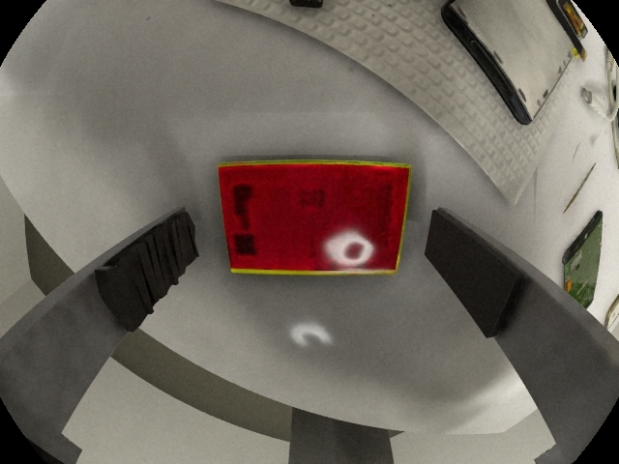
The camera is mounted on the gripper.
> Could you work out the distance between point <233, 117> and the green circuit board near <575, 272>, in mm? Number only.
259
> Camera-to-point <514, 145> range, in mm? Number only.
81
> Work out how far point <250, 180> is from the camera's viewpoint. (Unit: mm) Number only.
90
